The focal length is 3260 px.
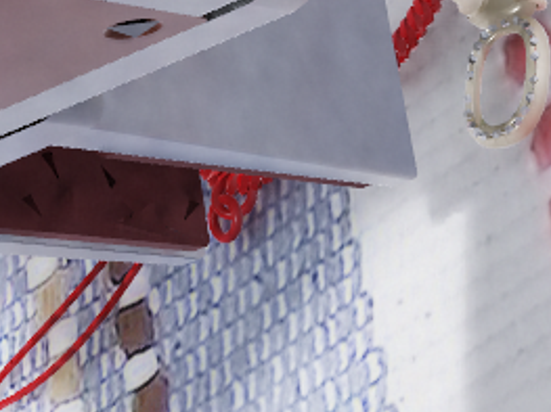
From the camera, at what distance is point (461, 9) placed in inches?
16.20

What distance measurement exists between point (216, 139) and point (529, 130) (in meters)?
0.086

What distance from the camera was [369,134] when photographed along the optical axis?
0.346 metres

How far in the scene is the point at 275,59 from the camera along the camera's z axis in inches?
13.24

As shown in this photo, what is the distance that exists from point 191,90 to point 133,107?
0.010 meters

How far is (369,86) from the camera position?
0.349 m

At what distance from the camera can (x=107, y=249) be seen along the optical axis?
35.9 cm

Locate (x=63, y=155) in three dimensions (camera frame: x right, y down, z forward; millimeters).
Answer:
(-23, -5, 354)

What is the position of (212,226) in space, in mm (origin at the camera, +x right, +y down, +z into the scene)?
(-8, 3, 434)

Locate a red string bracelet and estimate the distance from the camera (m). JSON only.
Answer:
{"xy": [417, 30], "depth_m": 0.419}

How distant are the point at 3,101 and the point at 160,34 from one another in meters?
0.017

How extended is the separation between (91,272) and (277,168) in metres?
0.115

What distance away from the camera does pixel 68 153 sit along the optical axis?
0.355m

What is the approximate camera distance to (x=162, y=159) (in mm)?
328

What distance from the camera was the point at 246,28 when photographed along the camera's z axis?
25.0cm
